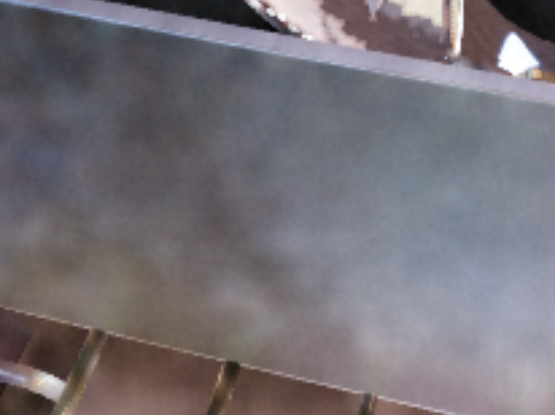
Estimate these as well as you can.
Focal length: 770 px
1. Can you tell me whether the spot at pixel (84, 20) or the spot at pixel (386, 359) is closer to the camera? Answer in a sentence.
The spot at pixel (84, 20) is closest.
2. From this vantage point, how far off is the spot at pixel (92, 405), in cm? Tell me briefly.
20.8 centimeters, roughly.
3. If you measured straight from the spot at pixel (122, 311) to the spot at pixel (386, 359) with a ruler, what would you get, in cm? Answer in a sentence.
That's roughly 5.4 centimeters.
